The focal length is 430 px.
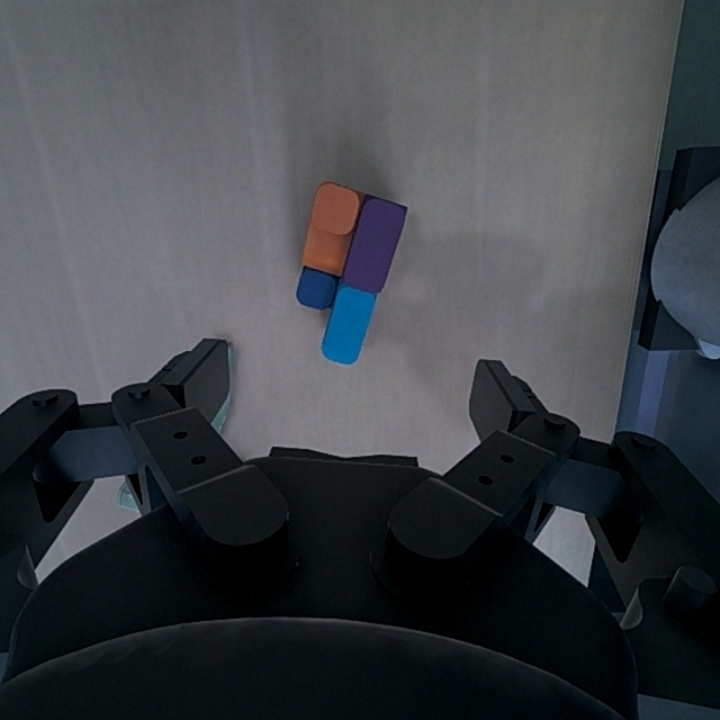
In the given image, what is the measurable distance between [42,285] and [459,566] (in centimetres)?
46.4

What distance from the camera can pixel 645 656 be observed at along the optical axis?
0.061 metres

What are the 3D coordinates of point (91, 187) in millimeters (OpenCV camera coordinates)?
(-229, -147, 365)

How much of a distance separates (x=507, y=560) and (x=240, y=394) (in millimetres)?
392

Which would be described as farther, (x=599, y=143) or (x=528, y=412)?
(x=599, y=143)

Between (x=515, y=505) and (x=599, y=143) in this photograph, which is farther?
(x=599, y=143)

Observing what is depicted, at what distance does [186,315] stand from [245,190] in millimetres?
128

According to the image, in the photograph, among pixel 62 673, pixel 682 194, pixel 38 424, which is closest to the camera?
pixel 62 673

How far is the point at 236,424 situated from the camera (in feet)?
1.453

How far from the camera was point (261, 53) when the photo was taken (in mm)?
332

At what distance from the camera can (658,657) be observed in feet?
0.200

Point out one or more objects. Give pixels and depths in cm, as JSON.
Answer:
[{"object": "colourful toy block tower", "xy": [338, 257], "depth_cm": 31.4}]

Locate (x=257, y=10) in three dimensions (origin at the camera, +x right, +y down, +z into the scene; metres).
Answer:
(-0.077, -0.263, 0.322)

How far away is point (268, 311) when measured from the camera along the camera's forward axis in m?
0.402

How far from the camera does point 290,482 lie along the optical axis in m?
0.080

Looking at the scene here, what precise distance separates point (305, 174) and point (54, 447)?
319 millimetres

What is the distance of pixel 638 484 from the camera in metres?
0.088

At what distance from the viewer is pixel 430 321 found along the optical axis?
0.405 m
